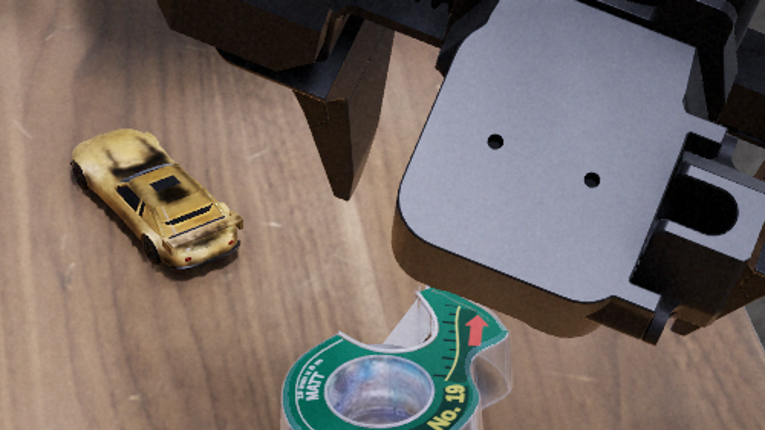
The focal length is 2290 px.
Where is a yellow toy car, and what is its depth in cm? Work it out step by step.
Pixel: (185, 224)
Edges: (130, 226), (183, 169)
Apparent size = √((183 − 130)² + (226 − 169)²) = 78 px
Real size ≈ 2.6 cm
Distance = focal length × real size / apparent size = 2290 × 2.6 / 78 = 76.3 cm
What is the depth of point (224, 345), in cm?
69.8
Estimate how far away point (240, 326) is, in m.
0.704
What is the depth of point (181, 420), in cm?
67.2
